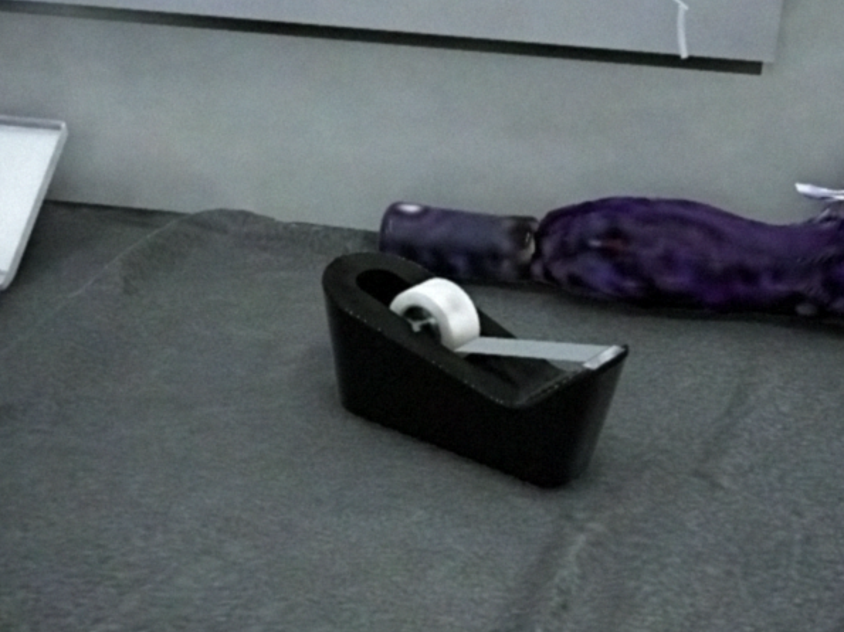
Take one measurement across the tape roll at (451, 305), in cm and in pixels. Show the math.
Physical size ≈ 4.0 cm
Opposite edges: (405, 291), (479, 332)
Size in pixels = √((479 − 405)² + (332 − 291)²) = 85 px
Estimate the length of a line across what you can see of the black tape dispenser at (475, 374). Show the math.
Physical size ≈ 14.3 cm
Opposite edges: (326, 317), (603, 424)
Size in pixels = √((603 − 326)² + (424 − 317)²) = 297 px
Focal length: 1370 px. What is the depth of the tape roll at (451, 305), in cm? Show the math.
Distance = focal length × physical size ÷ size in pixels = 1370 × 4.0 ÷ 85 = 64.5 cm
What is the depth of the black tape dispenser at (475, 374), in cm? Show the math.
Distance = focal length × physical size ÷ size in pixels = 1370 × 14.3 ÷ 297 = 66.0 cm
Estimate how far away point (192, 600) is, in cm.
54.4
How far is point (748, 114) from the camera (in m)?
0.81
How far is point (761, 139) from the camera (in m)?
0.82
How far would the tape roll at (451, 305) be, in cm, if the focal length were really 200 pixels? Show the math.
Distance = focal length × physical size ÷ size in pixels = 200 × 4.0 ÷ 85 = 9.4 cm
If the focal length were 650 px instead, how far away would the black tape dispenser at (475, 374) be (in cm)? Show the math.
Distance = focal length × physical size ÷ size in pixels = 650 × 14.3 ÷ 297 = 31.3 cm
